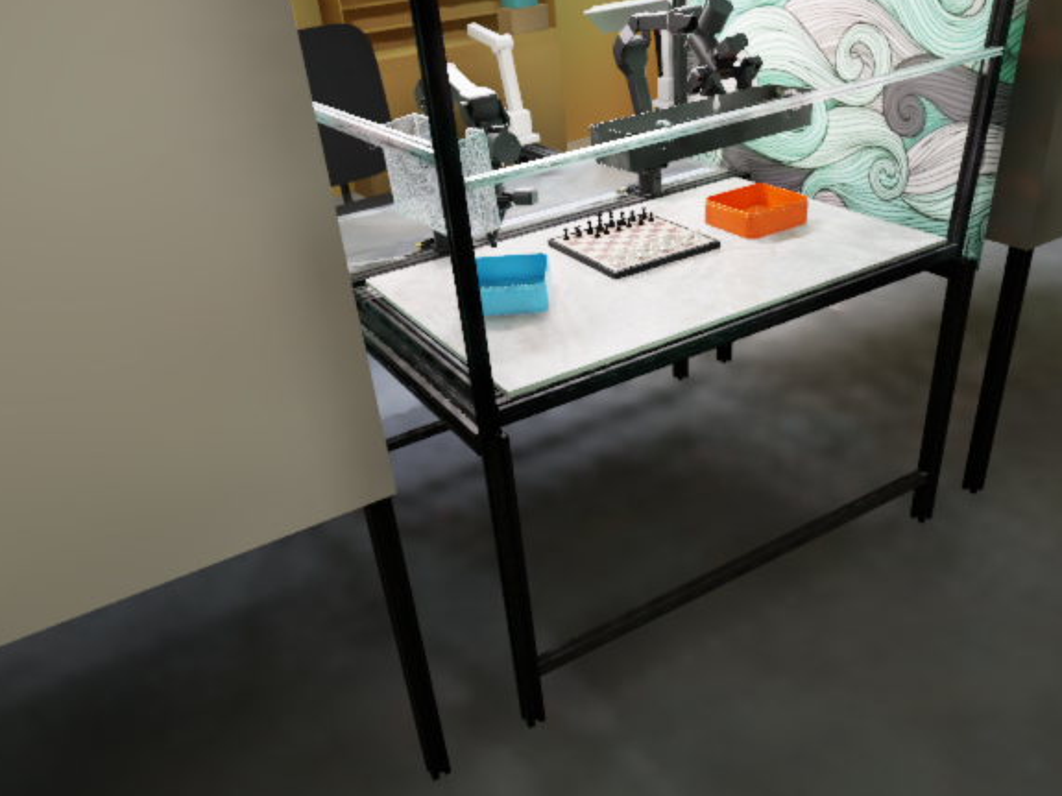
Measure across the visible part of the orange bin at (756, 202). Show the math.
Physical span ≈ 24.0 cm
Edges: (706, 225), (806, 196)
Span in the image = √((806 − 706)² + (225 − 196)²) = 104 px
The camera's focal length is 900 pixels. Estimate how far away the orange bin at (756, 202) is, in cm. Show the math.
Depth = focal length × physical span / span in the image = 900 × 24.0 / 104 = 207.7 cm
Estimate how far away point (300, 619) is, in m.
2.254
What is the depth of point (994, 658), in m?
1.953
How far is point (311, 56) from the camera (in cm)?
335.5
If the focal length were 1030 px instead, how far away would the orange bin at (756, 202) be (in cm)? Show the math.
Depth = focal length × physical span / span in the image = 1030 × 24.0 / 104 = 237.7 cm
